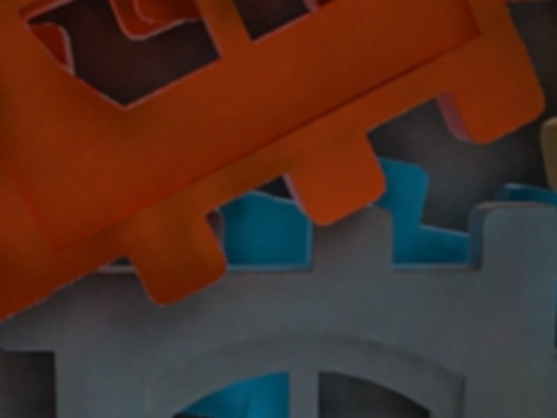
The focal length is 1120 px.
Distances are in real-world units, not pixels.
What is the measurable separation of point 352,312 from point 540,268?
16mm

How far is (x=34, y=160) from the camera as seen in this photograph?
0.087 meters

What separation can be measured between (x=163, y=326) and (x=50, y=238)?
0.043 feet

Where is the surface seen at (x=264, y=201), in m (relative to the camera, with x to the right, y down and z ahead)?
(-0.001, -0.001, 0.102)

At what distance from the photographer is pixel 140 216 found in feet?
0.290

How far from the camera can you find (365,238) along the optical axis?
0.096 meters

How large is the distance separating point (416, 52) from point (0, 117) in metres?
0.033

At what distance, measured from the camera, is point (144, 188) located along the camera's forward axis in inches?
3.52

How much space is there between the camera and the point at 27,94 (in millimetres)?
87

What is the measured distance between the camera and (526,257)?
0.096 meters

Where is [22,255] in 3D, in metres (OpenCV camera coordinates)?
(-0.020, 0.004, 0.087)

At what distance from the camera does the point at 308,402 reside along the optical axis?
0.319ft

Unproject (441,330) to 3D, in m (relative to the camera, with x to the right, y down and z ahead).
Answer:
(0.014, 0.010, 0.096)

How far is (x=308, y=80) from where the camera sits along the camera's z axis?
3.55 inches

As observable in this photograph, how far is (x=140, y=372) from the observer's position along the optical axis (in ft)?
0.312
